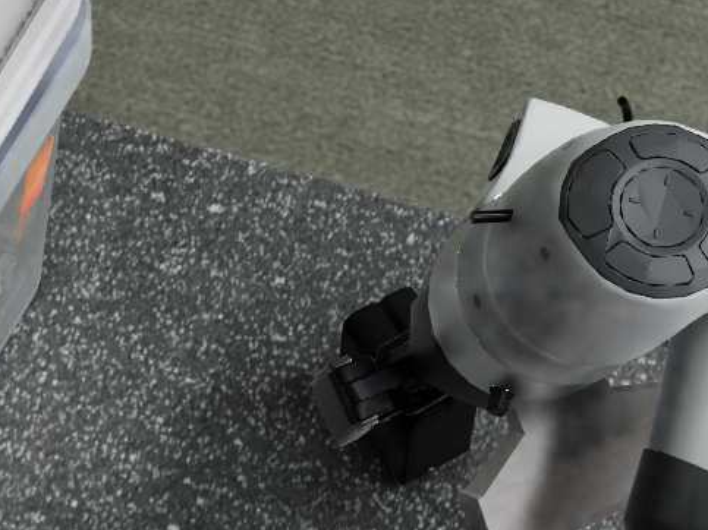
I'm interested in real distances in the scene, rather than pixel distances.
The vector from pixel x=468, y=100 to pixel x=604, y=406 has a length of 1.4 m.
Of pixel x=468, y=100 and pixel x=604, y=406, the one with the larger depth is pixel x=468, y=100.
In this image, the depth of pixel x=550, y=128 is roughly 1.2 m.
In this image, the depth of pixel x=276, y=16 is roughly 2.6 m.
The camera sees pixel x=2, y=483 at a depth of 1.4 m.
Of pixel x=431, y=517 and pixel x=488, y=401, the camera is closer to pixel x=488, y=401.
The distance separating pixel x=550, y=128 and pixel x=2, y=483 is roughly 0.3 m.
